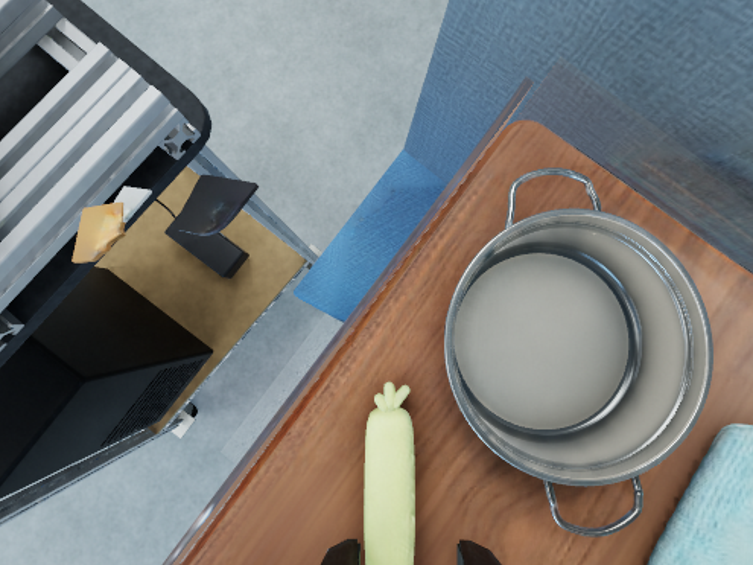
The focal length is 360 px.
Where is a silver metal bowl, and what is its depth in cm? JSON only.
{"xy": [600, 334], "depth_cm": 16.1}
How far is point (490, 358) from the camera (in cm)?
15.9
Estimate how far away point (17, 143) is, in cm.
16.1
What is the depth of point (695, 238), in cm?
16.8
